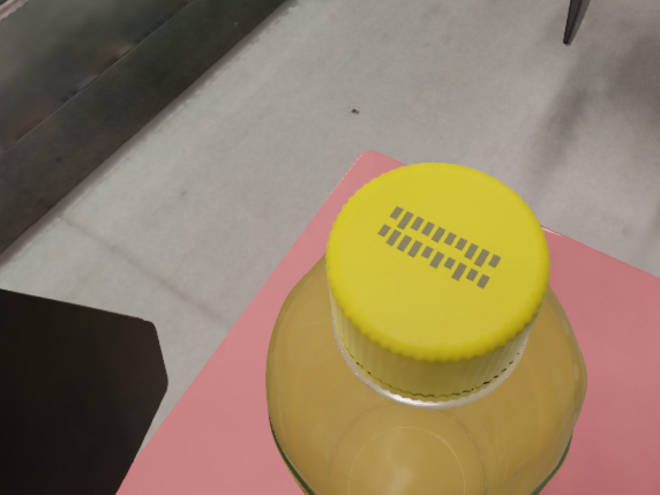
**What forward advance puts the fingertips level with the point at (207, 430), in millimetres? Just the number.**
137

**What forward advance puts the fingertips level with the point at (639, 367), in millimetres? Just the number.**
165

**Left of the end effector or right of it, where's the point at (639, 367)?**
right

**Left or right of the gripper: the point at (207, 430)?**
left

